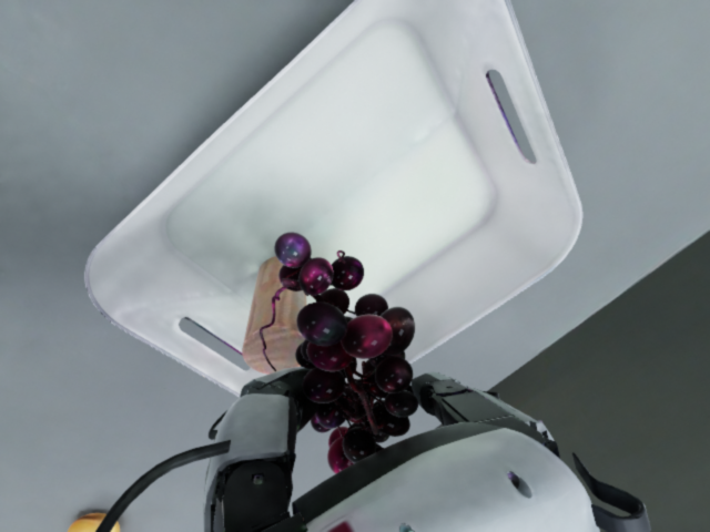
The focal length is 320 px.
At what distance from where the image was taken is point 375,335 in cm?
13.4

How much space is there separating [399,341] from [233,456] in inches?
3.15

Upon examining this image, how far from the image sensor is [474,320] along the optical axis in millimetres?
254

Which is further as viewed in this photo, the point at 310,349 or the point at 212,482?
the point at 310,349

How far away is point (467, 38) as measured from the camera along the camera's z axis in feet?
0.619

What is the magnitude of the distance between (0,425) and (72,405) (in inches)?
3.13

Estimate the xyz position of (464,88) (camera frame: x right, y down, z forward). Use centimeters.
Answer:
(7.7, -12.6, 22.4)

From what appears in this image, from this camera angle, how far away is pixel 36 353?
0.308 meters

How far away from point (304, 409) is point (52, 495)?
0.511 metres

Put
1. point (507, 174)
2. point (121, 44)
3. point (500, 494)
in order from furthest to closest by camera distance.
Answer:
point (507, 174)
point (121, 44)
point (500, 494)

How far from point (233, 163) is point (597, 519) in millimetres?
272

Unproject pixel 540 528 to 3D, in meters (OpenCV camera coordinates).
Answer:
(0.039, 0.056, 0.067)

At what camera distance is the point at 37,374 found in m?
0.320

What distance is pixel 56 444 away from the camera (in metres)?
0.373

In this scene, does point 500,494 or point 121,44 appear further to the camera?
point 121,44

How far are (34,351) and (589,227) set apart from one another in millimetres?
578

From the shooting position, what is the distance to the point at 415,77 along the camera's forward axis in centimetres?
24.0

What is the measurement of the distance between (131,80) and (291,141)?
111 mm

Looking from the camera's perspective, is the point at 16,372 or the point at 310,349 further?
the point at 16,372

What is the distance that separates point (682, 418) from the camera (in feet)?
1.328

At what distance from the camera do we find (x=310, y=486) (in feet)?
1.661

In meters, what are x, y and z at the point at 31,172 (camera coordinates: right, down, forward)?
(-0.238, -0.069, 0.233)

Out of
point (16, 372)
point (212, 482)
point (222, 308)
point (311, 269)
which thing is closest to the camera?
point (212, 482)
